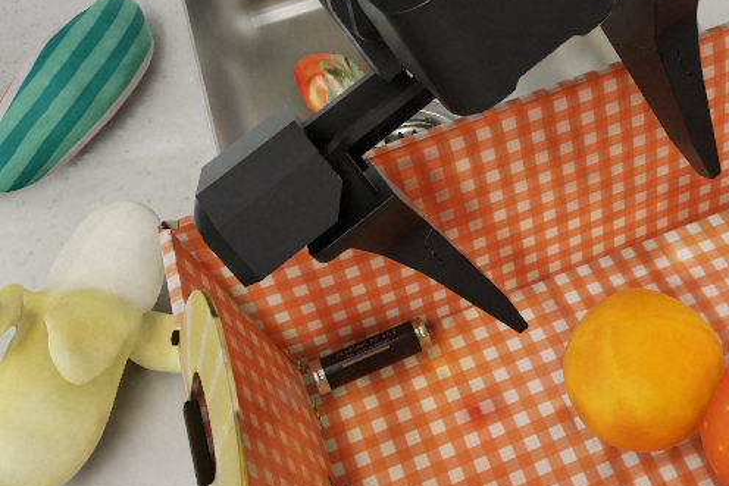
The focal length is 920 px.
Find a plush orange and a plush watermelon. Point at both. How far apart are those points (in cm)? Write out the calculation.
Plush orange: at (673, 372), depth ≈ 31.4 cm
Plush watermelon: at (85, 60), depth ≈ 47.8 cm
Gap in the image plane ≈ 29.8 cm
Depth gap = 47.8 − 31.4 = 16.4 cm
Total distance = √(gap in the image plane² + depth gap²) = √(29.8² + 16.4²) = 34.0 cm
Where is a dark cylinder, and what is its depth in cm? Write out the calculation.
Location: (329, 367)
Edge pixels: (314, 379), (427, 330)
Size in the image = √((427 − 314)² + (379 − 330)²) = 123 px
Physical size ≈ 4.9 cm
Depth = focal length × physical size ÷ size in the image = 920 × 4.9 ÷ 123 = 36.7 cm
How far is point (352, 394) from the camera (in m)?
0.376
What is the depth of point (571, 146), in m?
0.363
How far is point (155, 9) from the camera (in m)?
0.564
